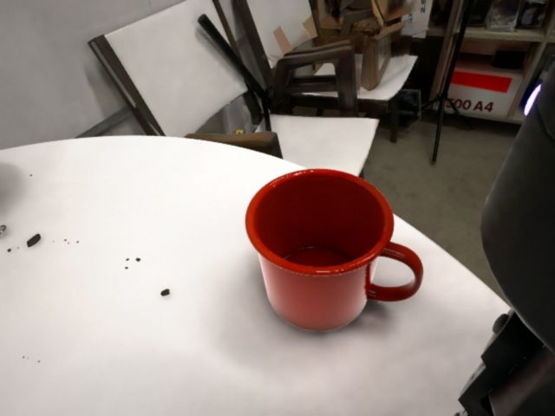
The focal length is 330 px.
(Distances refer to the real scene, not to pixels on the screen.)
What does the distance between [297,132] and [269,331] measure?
2.937 ft

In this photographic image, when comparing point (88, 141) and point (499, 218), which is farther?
point (88, 141)

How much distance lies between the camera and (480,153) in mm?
1551

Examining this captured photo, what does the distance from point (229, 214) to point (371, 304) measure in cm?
15.7

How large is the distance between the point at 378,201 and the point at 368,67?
110.4 centimetres

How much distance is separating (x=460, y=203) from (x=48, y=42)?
4.636 feet

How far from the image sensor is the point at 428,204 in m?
1.336

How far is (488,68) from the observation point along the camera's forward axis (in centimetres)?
153.1

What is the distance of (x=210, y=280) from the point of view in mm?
272

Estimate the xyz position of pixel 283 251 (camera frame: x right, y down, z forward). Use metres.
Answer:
(0.005, 0.037, 0.277)

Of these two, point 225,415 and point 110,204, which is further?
point 110,204

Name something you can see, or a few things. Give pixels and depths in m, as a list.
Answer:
- light stand [465, 17]: 1.280 m
- red mug [294, 243]: 0.280 m

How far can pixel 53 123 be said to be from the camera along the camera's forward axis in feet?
2.404

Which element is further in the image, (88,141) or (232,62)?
(232,62)

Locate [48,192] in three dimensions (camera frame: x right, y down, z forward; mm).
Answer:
(-259, -17, 373)

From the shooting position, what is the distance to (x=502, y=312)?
234 mm

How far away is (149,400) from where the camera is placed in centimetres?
20.9

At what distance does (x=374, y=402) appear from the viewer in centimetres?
19.9
